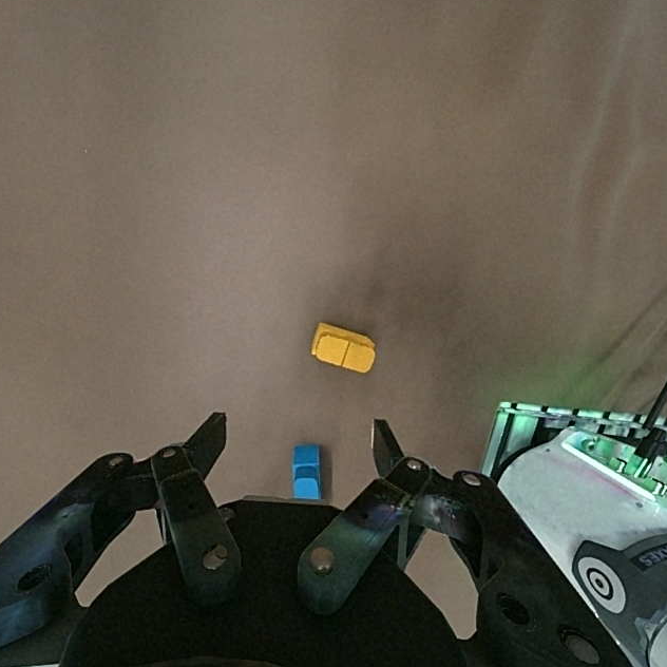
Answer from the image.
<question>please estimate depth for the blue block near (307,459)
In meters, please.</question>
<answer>0.313</answer>
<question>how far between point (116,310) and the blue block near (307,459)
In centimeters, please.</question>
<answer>29.9</answer>
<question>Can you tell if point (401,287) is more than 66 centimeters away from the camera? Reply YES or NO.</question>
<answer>NO</answer>
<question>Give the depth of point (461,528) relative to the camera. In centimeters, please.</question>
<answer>9.9</answer>
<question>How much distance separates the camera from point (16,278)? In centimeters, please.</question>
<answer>26.2</answer>
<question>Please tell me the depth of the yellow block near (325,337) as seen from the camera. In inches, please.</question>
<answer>10.1</answer>
